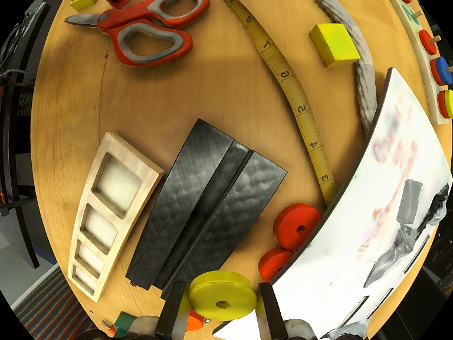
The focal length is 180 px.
To be level with the orange handled scissors at (x=121, y=28), the gripper must still advance 4.0 centimetres.
The small wooden tray at (x=97, y=215) lies roughly 12.3 centimetres from the fingertips.
For the fingers to line up with the orange handled scissors at (x=121, y=28), the hand should shift 8.5 centimetres to the left.
